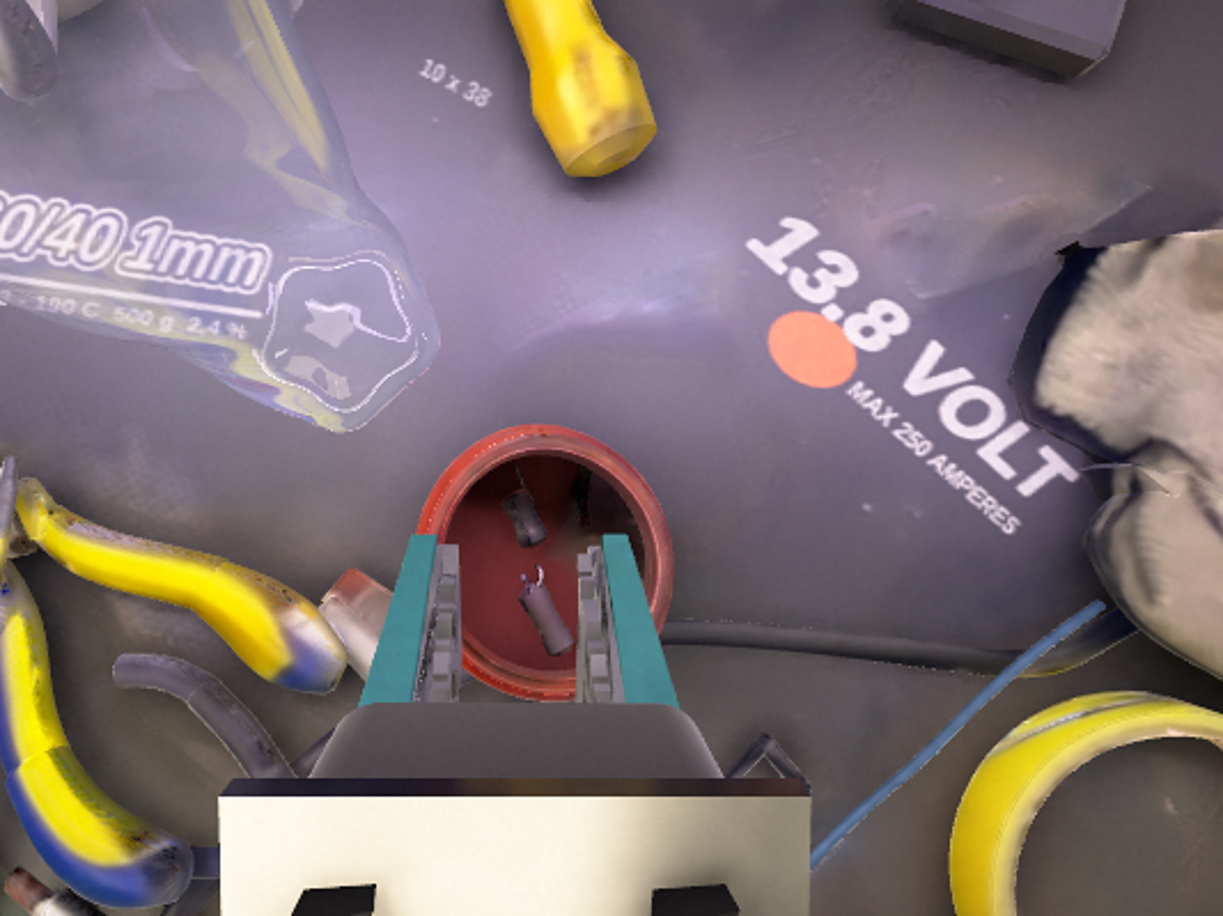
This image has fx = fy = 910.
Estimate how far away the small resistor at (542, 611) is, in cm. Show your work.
Real size ≈ 1.7 cm
Opposite edges: (531, 585), (561, 654)
Apparent size = √((561 − 531)² + (654 − 585)²) = 75 px
Distance from the camera = focal length × real size / apparent size = 910 × 1.7 / 75 = 20.6 cm
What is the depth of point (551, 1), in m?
0.23
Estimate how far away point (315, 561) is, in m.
0.23
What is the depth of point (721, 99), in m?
0.24
